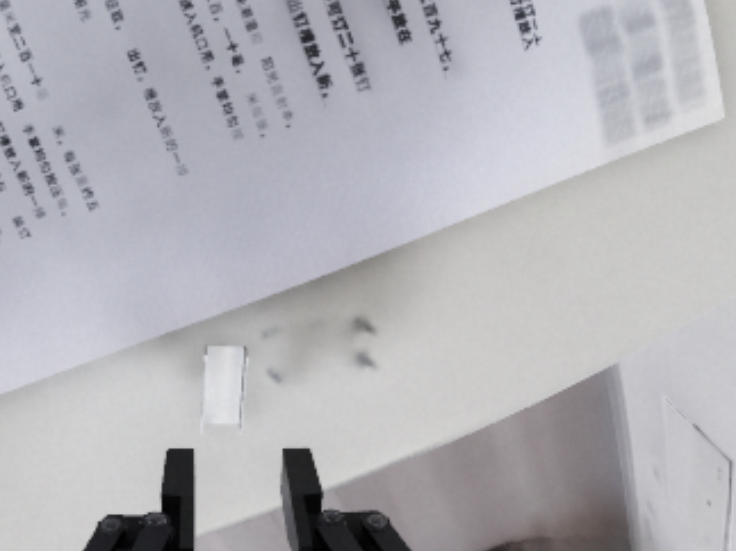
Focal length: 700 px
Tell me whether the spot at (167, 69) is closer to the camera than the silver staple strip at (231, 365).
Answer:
Yep.
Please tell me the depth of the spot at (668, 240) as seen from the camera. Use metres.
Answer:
0.229m.
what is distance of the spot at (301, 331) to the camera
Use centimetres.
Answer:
20.8cm from the camera.
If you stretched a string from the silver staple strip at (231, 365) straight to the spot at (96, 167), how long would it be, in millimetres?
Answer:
It comes to 72mm.
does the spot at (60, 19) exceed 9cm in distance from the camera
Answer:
Yep.
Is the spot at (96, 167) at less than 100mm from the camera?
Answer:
Nope.
